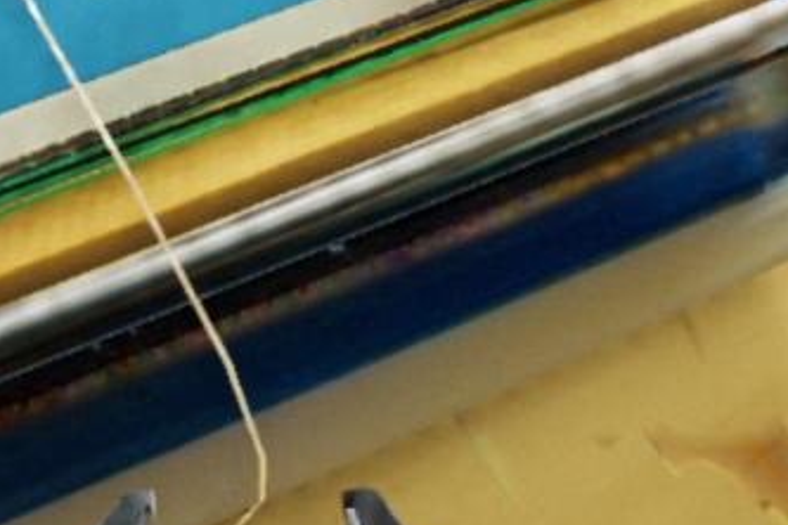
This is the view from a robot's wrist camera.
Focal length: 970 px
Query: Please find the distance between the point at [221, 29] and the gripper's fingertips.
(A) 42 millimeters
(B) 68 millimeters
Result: B
